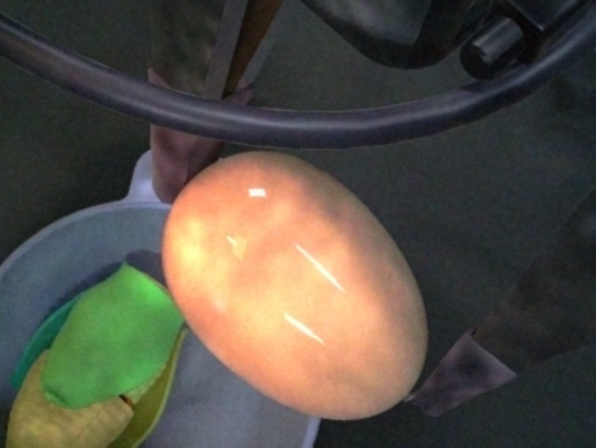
Out of the light brown ovoid @ (268, 276) and the toy vegetable @ (83, 372), closest to the camera is the light brown ovoid.
The distance between the lens and pixel (480, 113) is 0.279 m.
From the viewpoint of this photo, pixel (549, 431) is 0.736 m away.
The distance from the toy vegetable @ (83, 372) to pixel (480, 113) is 0.431 m.
